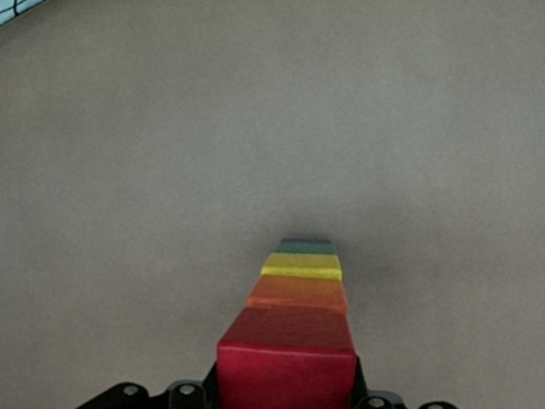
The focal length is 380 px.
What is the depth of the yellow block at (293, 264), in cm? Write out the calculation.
Real span ≈ 5.0 cm
Edges: (266, 262), (340, 268)
Span in pixels = √((340 - 266)² + (268 - 262)²) = 74 px
Depth = focal length × real span / span in pixels = 380 × 5.0 / 74 = 25.7 cm
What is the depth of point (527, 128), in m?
0.36
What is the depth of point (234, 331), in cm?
13.4
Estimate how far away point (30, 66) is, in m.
0.34
